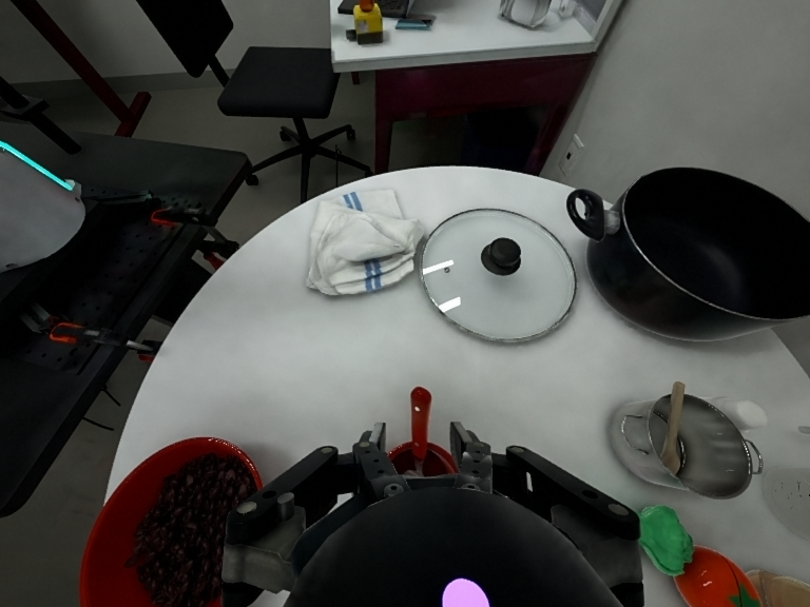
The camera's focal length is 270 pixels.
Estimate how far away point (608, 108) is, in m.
0.818
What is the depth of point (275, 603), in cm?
27.4
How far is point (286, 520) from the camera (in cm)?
9.3
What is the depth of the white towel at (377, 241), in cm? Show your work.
Actual span ≈ 18.2 cm
Edges: (310, 241), (418, 241)
Span in the image = 418 - 310 = 108 px
Depth = focal length · actual span / span in the image = 270 · 18.2 / 108 = 45.5 cm
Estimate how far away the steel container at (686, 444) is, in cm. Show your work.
Actual span ≈ 9.7 cm
Edges: (675, 487), (698, 398)
Span in the image = √((698 - 675)² + (487 - 398)²) = 92 px
Depth = focal length · actual span / span in the image = 270 · 9.7 / 92 = 28.5 cm
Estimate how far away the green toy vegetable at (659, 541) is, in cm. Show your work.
Actual span ≈ 4.3 cm
Edges: (645, 550), (683, 527)
Span in the image = √((683 - 645)² + (550 - 527)²) = 44 px
Depth = focal length · actual span / span in the image = 270 · 4.3 / 44 = 26.4 cm
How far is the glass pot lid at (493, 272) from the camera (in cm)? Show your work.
Actual span ≈ 24.6 cm
Edges: (426, 239), (570, 311)
Span in the image = √((570 - 426)² + (311 - 239)²) = 161 px
Depth = focal length · actual span / span in the image = 270 · 24.6 / 161 = 41.3 cm
